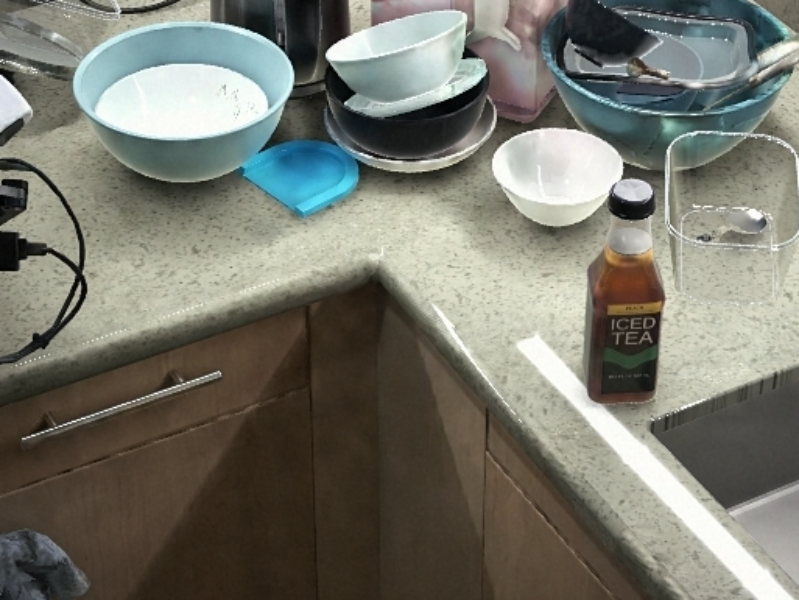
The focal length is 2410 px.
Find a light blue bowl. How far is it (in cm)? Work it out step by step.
Pixel: (211, 155)
Opposite edges: (76, 102), (285, 102)
Size in the image = 285 - 76 = 209 px
Actual size ≈ 20.5 cm
Depth = focal length × actual size / size in the image = 2410 × 20.5 / 209 = 236.4 cm
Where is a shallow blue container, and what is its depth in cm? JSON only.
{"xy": [320, 172], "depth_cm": 245.0}
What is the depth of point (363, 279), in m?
2.347
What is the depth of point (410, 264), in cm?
233.3
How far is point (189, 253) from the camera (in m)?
2.339
